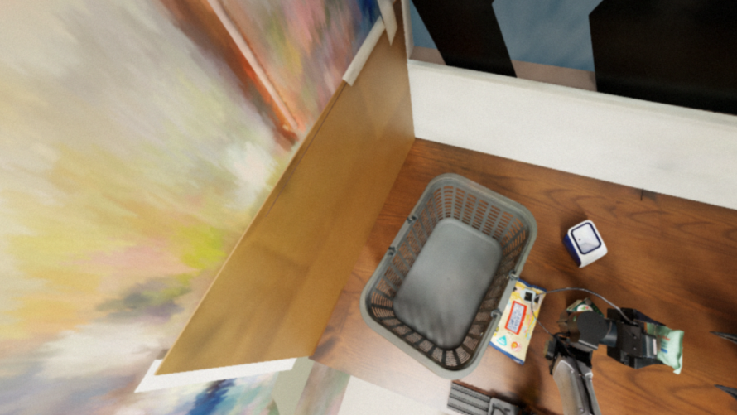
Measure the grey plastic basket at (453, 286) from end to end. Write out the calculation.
True size ≈ 43.9 cm
Endpoints: (407, 354), (489, 188)
Size in the image = √((489 - 407)² + (354 - 188)²) = 185 px
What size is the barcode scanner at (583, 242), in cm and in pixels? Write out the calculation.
True size ≈ 12.4 cm
Endpoints: (574, 226), (593, 261)
Size in the image = √((593 - 574)² + (261 - 226)²) = 40 px
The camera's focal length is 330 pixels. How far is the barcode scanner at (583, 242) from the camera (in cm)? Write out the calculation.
Distance from the camera = focal length · true size / size in the image = 330 · 12.4 / 40 = 102.3 cm
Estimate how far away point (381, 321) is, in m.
0.78
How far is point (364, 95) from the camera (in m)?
0.77
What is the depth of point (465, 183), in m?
0.89
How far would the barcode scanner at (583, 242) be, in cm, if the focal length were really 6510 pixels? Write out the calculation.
Distance from the camera = focal length · true size / size in the image = 6510 · 12.4 / 40 = 2018.1 cm
